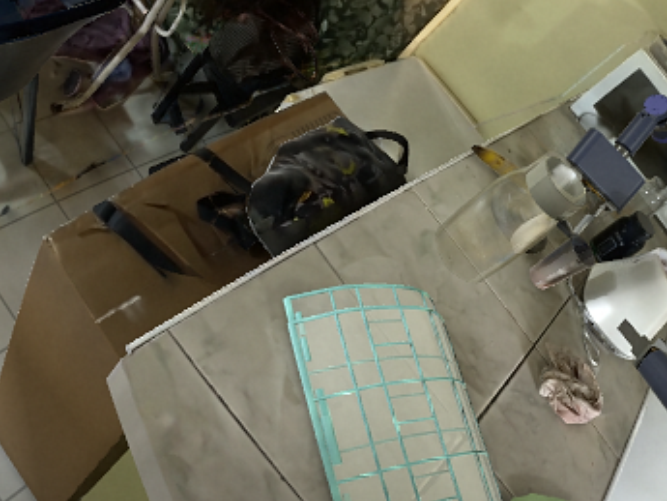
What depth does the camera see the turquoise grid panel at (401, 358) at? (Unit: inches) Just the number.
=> 31.5
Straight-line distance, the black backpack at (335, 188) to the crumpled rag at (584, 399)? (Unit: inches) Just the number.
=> 22.2
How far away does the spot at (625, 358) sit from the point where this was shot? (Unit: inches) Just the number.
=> 46.3
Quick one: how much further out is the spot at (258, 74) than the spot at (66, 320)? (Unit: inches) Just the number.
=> 45.2
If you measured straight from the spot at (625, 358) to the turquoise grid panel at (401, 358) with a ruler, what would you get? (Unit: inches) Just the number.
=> 23.8
